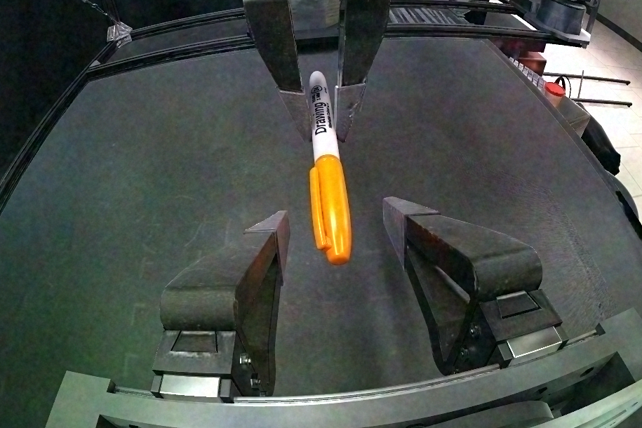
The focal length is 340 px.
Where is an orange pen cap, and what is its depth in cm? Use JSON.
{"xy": [322, 187], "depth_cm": 14.1}
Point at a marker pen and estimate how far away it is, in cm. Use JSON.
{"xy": [317, 108], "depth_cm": 18.0}
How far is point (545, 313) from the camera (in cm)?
6.8
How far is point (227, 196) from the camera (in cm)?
30.2
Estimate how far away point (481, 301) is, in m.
0.076
